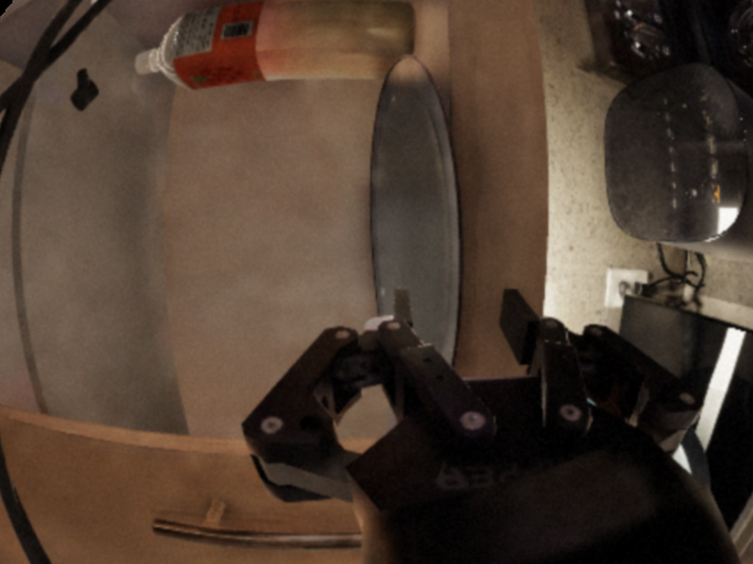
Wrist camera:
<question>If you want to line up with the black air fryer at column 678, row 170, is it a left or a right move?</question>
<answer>Right</answer>
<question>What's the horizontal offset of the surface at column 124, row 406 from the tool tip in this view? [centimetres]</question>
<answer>Left by 34.7 cm</answer>
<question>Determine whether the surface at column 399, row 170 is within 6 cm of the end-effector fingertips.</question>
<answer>No</answer>
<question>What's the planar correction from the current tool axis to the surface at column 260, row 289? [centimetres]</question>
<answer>Left by 21.6 cm / down by 9.5 cm</answer>
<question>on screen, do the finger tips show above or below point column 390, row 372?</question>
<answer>Above</answer>
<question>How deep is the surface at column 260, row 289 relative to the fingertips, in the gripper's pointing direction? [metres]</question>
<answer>About 0.260 m</answer>
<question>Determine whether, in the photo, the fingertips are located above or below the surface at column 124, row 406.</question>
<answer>Above</answer>
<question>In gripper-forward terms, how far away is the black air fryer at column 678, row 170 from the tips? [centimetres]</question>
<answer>About 20.8 cm</answer>
